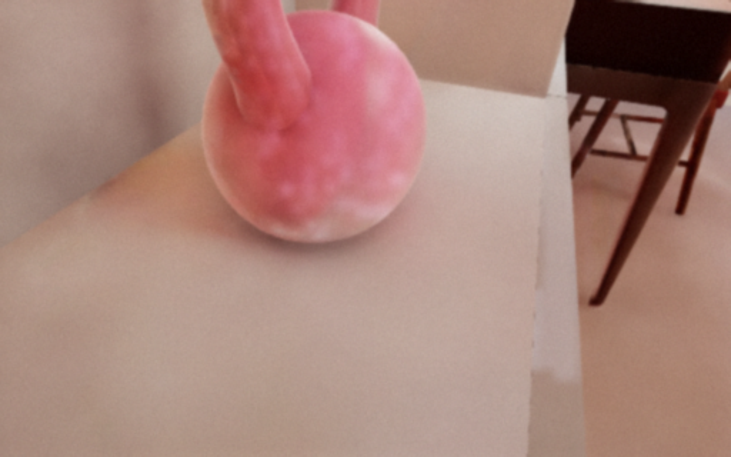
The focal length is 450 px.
The distance of the pink vase at (313, 87) from pixel (321, 36) is about 2.8 cm.
The pink vase at (313, 87) has a depth from the camera of 19.5 cm.
Relative to the camera, pixel (436, 444) sits at a depth of 16.4 cm.
The real-world distance between pixel (369, 259) and pixel (454, 204) is approximately 7.8 cm.
The camera is separated from pixel (454, 204) by 28.9 cm.
The photo places pixel (636, 279) at a depth of 136.3 cm.
